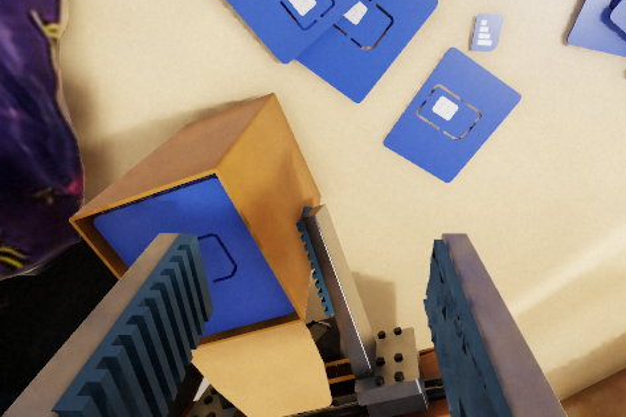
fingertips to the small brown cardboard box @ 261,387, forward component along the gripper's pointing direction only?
0.018 metres

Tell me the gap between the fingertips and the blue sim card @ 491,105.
0.127 metres

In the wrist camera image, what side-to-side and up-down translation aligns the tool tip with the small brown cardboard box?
left 0.025 metres, down 0.072 metres

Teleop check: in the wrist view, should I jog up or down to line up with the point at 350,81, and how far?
up 0.027 metres

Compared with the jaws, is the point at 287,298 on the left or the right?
left

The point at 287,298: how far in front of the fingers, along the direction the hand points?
0.022 metres

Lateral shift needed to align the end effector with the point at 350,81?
right 0.009 metres

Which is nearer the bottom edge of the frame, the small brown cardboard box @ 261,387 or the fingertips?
the small brown cardboard box @ 261,387

